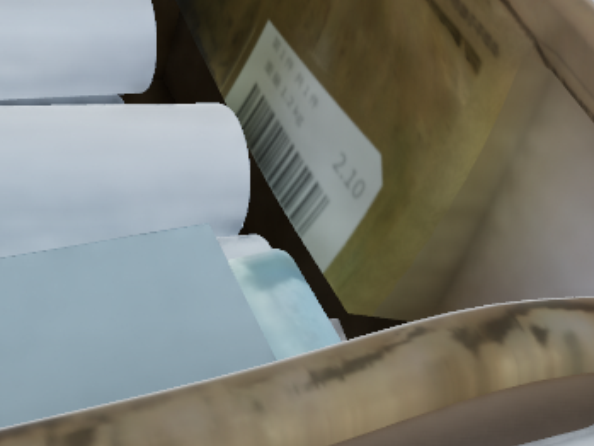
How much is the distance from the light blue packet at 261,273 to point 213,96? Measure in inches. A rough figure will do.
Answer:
9 inches.
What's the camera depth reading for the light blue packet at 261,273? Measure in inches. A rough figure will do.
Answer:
9 inches.
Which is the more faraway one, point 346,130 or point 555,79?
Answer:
Point 346,130.
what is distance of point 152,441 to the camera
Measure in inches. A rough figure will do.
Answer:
4 inches.
